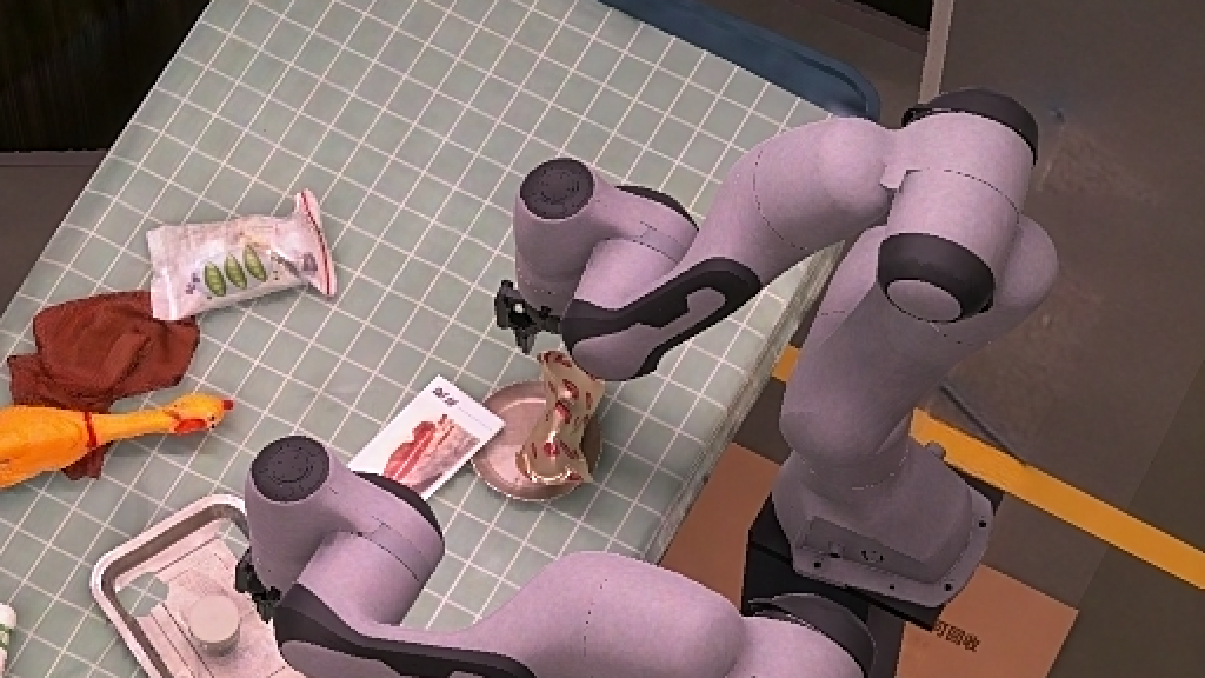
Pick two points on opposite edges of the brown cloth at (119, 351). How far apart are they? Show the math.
Actual size ~ 19.7 cm
Edges: (7, 362), (197, 345)
Size in pixels = sqrt((197 - 7)**2 + (362 - 345)**2) = 191 px
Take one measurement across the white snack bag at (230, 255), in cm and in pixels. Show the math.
Actual size ~ 18.4 cm
Edges: (153, 268), (326, 241)
Size in pixels = sqrt((326 - 153)**2 + (268 - 241)**2) = 175 px
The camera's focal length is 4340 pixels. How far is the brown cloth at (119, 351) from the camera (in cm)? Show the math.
Depth = focal length * actual size / size in pixels = 4340 * 19.7 / 191 = 447.6 cm
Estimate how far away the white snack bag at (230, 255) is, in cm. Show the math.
Depth = focal length * actual size / size in pixels = 4340 * 18.4 / 175 = 456.3 cm
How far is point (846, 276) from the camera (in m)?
4.109
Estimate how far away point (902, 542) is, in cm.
430.9
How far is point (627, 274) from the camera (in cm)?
404.7
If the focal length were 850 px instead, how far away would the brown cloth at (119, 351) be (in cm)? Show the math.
Depth = focal length * actual size / size in pixels = 850 * 19.7 / 191 = 87.7 cm
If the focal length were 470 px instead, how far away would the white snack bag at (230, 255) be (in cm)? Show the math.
Depth = focal length * actual size / size in pixels = 470 * 18.4 / 175 = 49.4 cm
